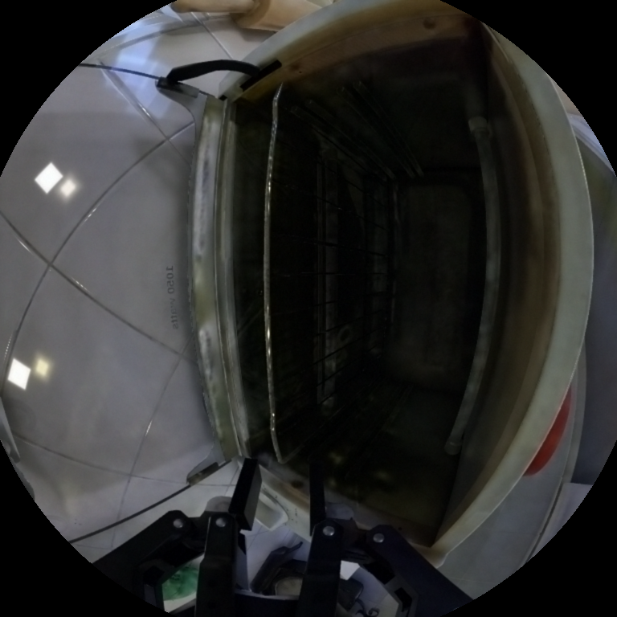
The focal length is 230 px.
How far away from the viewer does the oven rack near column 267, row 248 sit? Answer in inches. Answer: 4.3 in
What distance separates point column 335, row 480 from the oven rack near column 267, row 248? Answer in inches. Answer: 6.4 in
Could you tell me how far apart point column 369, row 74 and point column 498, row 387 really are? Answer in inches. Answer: 7.6 in
